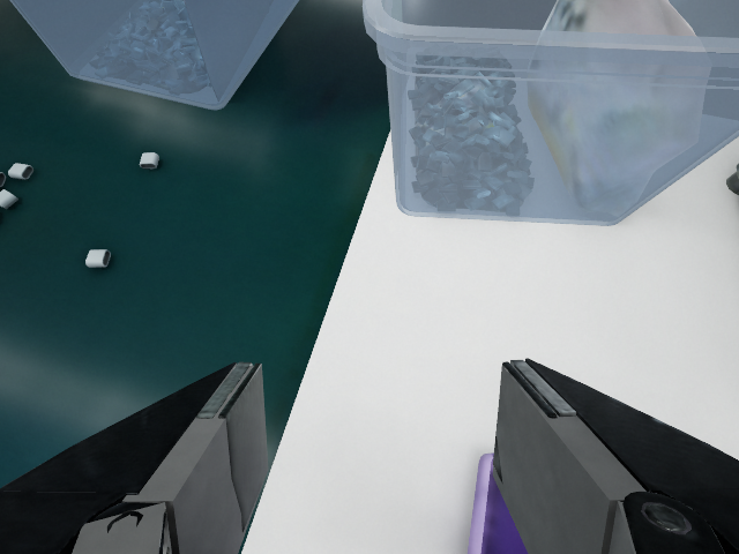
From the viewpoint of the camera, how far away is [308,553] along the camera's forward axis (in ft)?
0.52

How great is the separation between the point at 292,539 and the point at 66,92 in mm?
348

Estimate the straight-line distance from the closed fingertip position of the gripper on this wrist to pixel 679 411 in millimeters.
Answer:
183

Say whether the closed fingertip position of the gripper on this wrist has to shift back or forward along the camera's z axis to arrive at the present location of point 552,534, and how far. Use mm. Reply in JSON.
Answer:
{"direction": "back", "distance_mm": 27}

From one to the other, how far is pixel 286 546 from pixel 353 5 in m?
0.41

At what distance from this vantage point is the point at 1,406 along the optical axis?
18.3cm

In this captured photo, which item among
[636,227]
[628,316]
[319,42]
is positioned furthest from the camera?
[319,42]

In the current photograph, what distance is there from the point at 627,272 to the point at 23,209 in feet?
1.22

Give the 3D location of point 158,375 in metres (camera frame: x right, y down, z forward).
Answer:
(-0.108, 0.051, 0.191)

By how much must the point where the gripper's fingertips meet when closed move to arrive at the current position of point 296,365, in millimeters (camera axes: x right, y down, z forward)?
(-41, 15, 109)

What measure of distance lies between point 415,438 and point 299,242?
12.7cm

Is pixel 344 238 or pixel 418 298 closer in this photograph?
pixel 418 298

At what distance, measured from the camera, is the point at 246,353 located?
0.646 ft

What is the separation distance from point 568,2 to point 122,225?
0.969 feet

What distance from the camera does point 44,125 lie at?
0.27 m

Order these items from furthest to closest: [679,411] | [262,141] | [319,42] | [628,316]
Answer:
[319,42] → [262,141] → [628,316] → [679,411]

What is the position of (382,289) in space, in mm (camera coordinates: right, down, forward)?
(7, 7, 212)

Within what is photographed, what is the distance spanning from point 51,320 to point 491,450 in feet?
0.79

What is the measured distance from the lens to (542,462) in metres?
0.06

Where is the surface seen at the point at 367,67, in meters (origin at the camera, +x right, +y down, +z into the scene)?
(-0.002, -0.170, 0.304)

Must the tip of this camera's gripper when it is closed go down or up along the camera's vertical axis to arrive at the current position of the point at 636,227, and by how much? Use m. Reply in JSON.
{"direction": "up", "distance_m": 0.062}

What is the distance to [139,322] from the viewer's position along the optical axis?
204 millimetres

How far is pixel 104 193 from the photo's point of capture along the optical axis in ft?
0.80

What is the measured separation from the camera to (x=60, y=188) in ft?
0.80

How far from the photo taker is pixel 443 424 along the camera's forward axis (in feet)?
0.59

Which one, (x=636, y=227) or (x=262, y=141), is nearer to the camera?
(x=636, y=227)
